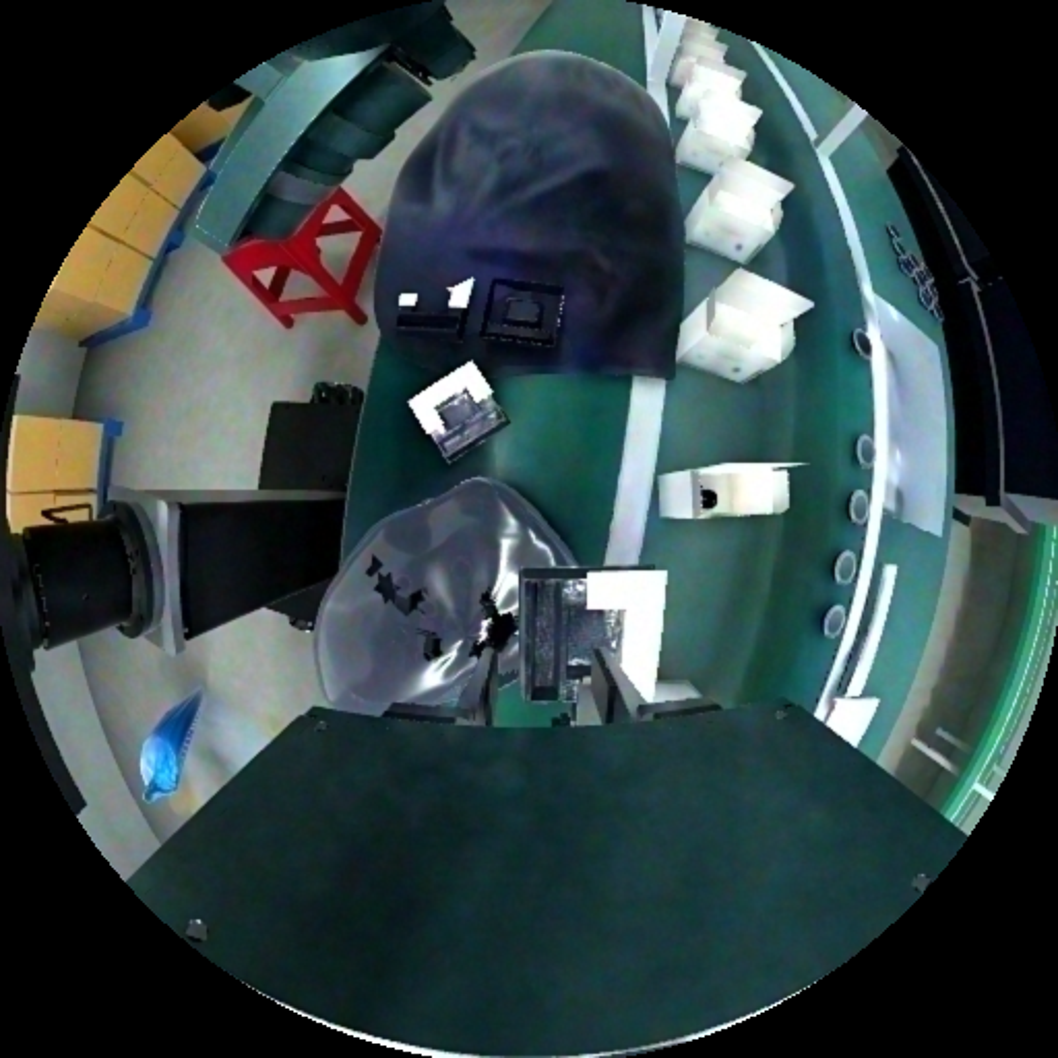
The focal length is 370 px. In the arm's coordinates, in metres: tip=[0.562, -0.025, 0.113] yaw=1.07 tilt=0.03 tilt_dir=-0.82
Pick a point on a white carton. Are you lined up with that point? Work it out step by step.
White carton: pixel (728, 333)
Going straight down, the gripper lands at: (542, 636)
Gap right in the image ~ 0.242 m
Gap up in the image ~ 0.299 m
Image right, in the arm's axes = (cos(yaw), sin(yaw)) = (cos(1.07), sin(1.07)) = (0.480, 0.877)
Image up, in the arm's axes = (-sin(yaw), cos(yaw)) = (-0.877, 0.480)
Move = gap right * image right + gap up * image up = 0.242 * (0.480, 0.877) + 0.299 * (-0.877, 0.480) = (-0.146, 0.356) m
Goal = tip + move = (0.562, -0.025) + (-0.146, 0.356) = (0.416, 0.331) m
Distance to move = sqrt((-0.146)**2 + 0.356**2) = 0.385 m
Lined up (within 0.02 m)? 0.385 >= 0.02, so no
